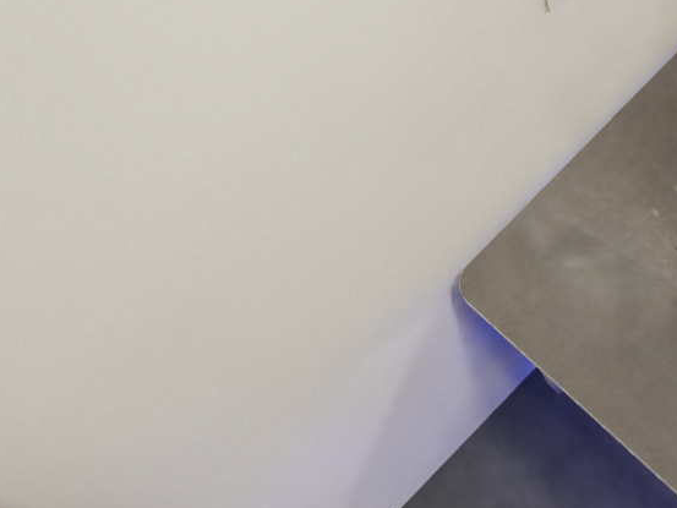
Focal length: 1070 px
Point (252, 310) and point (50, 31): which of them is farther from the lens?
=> point (252, 310)
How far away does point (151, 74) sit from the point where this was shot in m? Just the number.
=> 1.19
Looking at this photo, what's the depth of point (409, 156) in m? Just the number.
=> 1.66
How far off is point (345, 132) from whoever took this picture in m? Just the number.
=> 1.51
